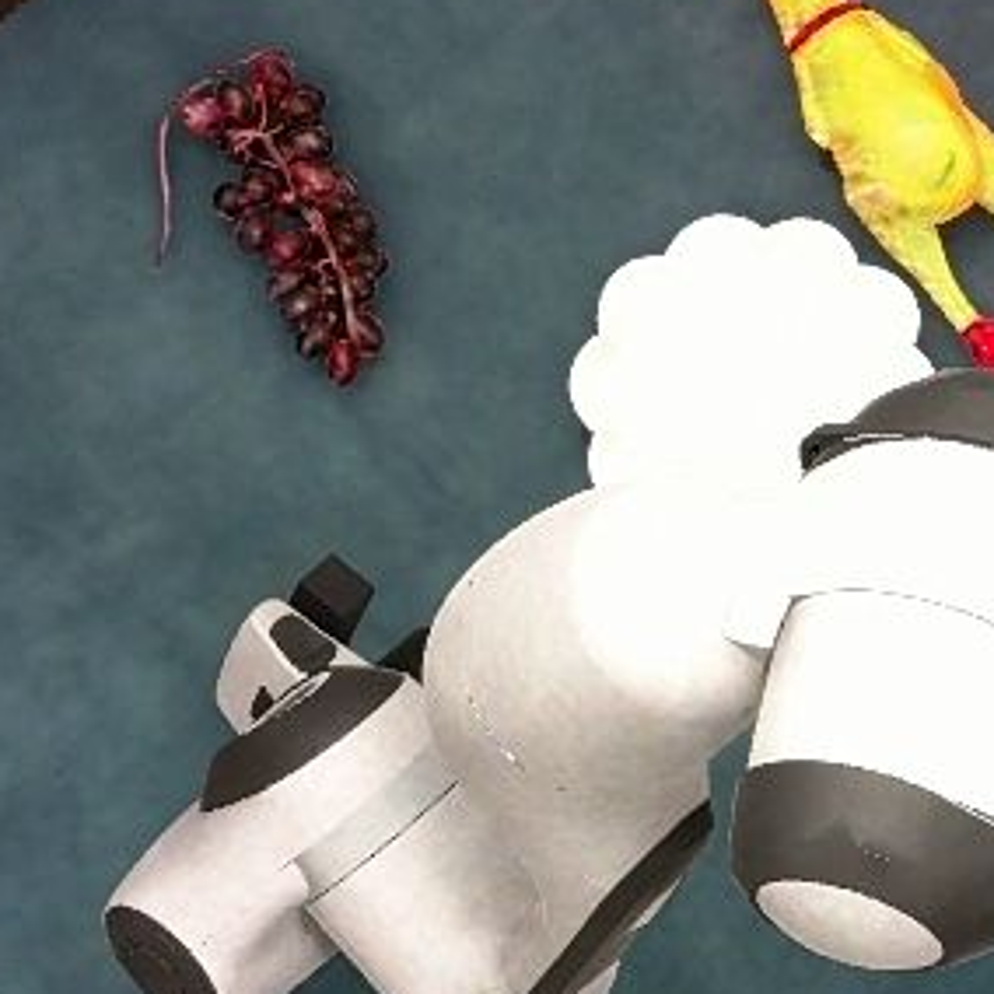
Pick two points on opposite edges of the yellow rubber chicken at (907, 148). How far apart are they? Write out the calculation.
Physical size ≈ 7.0 cm
Endpoints: (847, 195), (964, 105)
Size in the image = sqrt((964 - 847)^2 + (195 - 105)^2) = 148 px
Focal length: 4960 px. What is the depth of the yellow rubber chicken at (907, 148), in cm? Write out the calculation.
Depth = focal length * physical size / size in the image = 4960 * 7.0 / 148 = 234.6 cm
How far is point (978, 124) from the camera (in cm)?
235.4
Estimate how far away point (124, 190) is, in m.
2.378
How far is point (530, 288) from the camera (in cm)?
236.5
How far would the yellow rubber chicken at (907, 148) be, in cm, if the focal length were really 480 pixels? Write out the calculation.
Depth = focal length * physical size / size in the image = 480 * 7.0 / 148 = 22.7 cm
